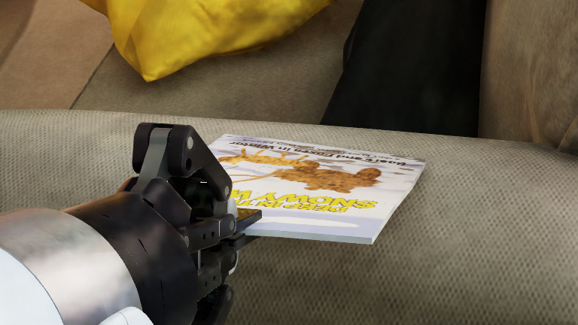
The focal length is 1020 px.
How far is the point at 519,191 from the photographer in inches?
26.98

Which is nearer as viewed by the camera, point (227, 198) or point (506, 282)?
point (227, 198)

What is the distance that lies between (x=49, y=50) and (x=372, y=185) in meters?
1.80

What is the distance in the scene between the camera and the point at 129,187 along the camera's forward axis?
44.6 centimetres

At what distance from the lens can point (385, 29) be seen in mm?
1051

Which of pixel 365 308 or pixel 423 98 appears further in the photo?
pixel 423 98

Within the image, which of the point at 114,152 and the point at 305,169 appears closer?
the point at 305,169

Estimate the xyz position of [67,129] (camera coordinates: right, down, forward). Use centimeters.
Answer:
(-17.8, -2.7, 81.3)

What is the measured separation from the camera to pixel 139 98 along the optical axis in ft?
4.19

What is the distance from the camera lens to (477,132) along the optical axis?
1.06 metres

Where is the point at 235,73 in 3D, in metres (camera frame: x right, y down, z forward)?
(-0.069, -0.114, 1.293)

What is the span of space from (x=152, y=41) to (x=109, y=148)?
506mm

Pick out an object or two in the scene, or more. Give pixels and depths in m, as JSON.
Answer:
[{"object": "book", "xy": [285, 191], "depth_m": 0.609}]

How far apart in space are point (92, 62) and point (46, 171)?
1531mm

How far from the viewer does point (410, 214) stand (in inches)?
26.84

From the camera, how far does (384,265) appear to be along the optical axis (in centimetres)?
65.9

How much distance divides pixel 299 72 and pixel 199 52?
129 mm

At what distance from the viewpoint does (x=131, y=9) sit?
127.9cm
